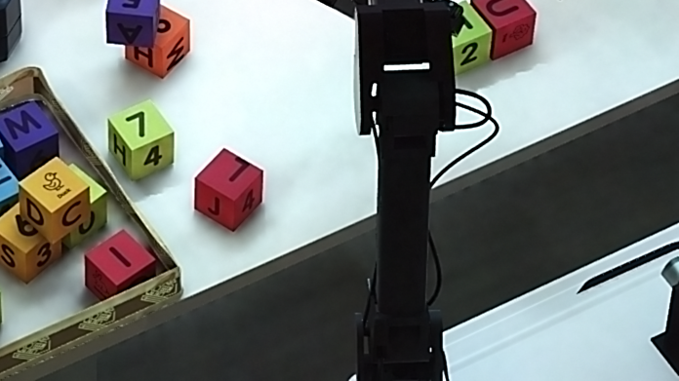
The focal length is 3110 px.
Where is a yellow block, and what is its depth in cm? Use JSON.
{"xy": [54, 196], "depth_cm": 302.9}
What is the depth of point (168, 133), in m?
3.152
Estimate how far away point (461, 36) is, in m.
3.249
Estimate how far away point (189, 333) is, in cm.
395.4
